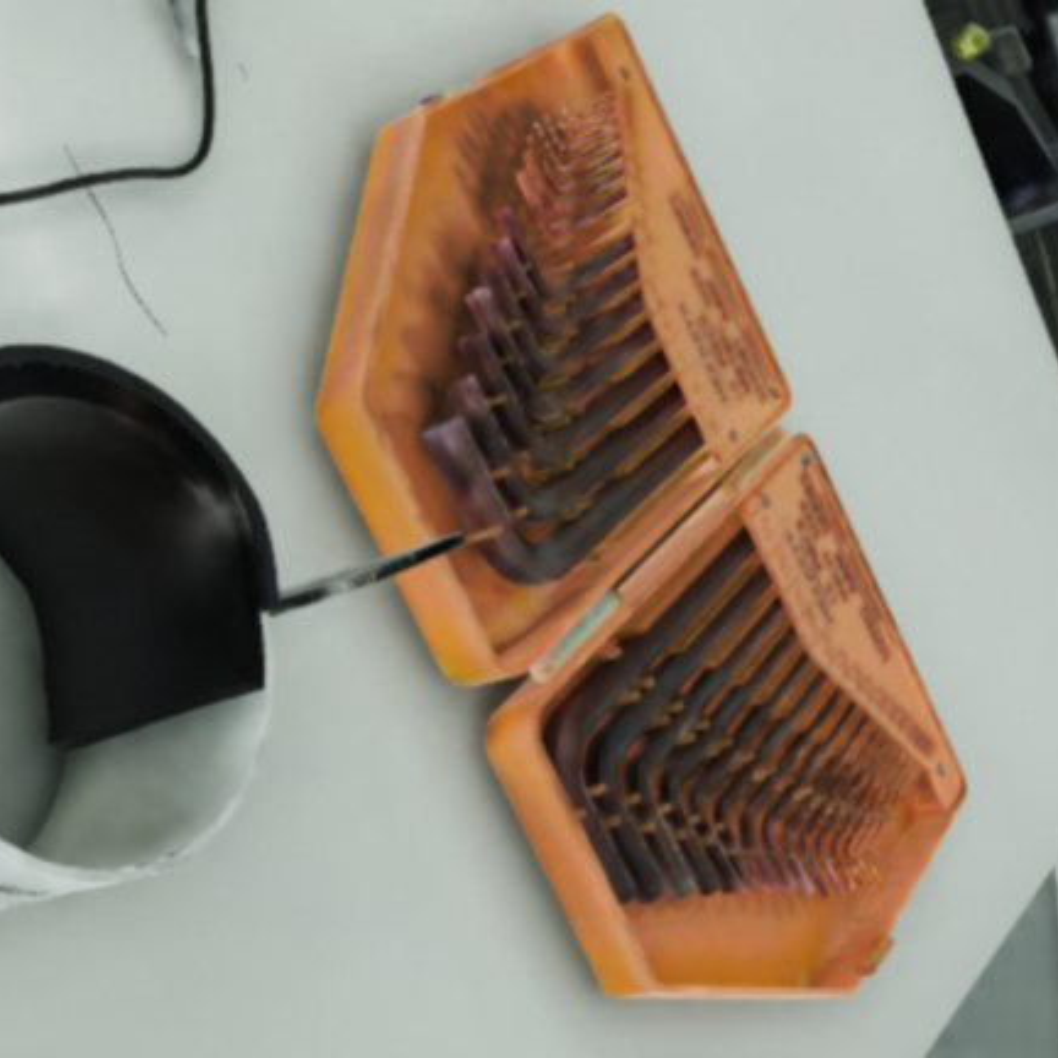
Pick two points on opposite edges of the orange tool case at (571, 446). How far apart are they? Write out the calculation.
Physical size ≈ 27.1 cm
Edge pixels: (418, 107), (821, 996)
Size in pixels = √((821 − 418)² + (996 − 107)²) = 976 px
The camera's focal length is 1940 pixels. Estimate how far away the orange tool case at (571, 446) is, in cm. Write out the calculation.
Depth = focal length × physical size ÷ size in pixels = 1940 × 27.1 ÷ 976 = 53.9 cm
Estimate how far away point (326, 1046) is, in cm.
40.2
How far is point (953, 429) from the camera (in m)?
0.734
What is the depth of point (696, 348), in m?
0.560
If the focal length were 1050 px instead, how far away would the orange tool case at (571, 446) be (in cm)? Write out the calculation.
Depth = focal length × physical size ÷ size in pixels = 1050 × 27.1 ÷ 976 = 29.2 cm
